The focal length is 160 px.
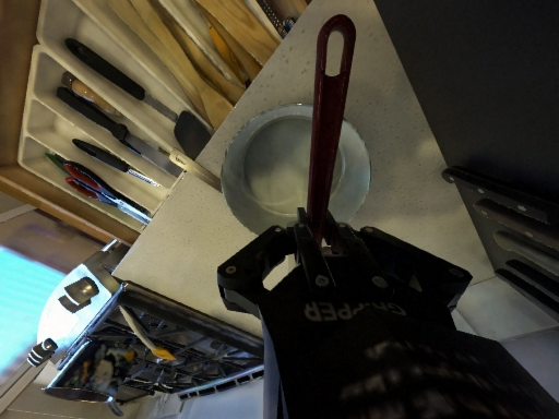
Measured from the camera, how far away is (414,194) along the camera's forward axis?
270 millimetres

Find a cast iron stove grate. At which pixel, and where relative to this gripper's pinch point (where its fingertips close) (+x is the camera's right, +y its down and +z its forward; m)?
[206,381], offset (-0.353, 0.750, 0.541)

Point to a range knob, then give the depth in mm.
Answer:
(91, 289), 384 mm

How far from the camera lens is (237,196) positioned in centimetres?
23.0

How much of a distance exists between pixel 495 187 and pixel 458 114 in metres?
0.087

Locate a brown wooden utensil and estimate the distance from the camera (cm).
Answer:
(249,72), 27.1 cm

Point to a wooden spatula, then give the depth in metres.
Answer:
(169, 60), 0.280 metres

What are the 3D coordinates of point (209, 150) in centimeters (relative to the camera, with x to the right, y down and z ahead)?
(-10.3, -8.7, 23.8)

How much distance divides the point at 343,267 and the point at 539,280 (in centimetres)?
33.8

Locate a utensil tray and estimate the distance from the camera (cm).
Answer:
(95,18), 24.7 cm

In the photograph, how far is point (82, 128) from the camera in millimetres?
329

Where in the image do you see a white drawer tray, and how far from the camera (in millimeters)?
(58,133), 370 millimeters

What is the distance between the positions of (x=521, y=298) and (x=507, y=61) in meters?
0.499

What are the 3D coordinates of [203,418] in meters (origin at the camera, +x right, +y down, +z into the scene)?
(-0.336, 0.926, 0.719)

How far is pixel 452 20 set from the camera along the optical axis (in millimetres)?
119

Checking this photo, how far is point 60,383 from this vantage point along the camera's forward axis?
0.405 metres

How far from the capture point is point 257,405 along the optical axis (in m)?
0.592

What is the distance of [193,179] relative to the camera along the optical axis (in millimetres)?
263

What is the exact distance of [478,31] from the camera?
0.111 meters

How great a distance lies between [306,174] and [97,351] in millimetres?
751

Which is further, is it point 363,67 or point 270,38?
point 270,38

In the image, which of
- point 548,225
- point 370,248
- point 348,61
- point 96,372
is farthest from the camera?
point 96,372

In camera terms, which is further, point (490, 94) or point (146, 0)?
point (146, 0)
